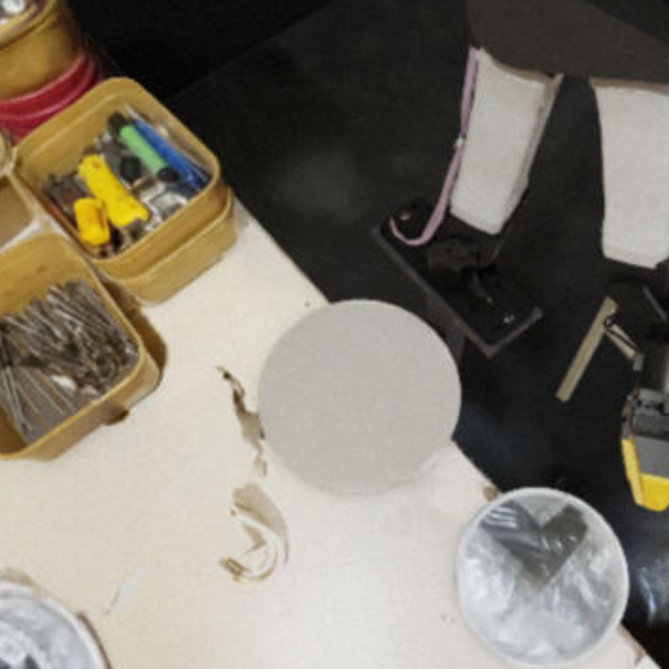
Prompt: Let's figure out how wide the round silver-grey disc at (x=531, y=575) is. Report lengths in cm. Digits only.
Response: 16.5

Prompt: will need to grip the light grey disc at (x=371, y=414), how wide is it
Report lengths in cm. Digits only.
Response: 21.0

